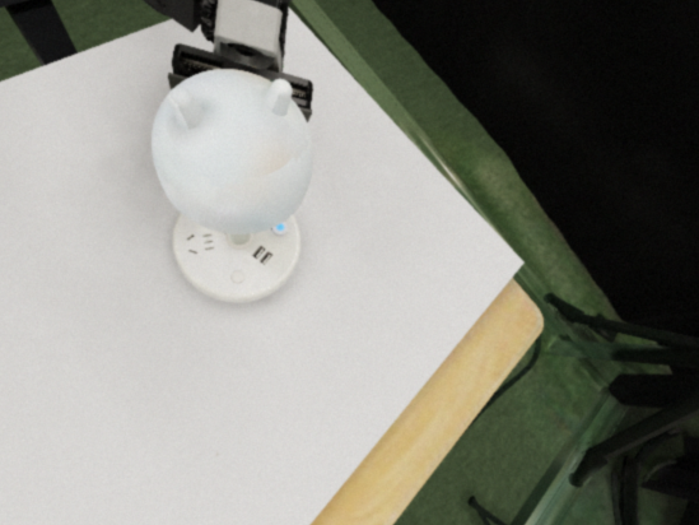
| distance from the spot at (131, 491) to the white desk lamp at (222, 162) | 26.8cm. |
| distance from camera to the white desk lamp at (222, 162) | 16.0cm. |
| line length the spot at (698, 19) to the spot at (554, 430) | 110.8cm. |
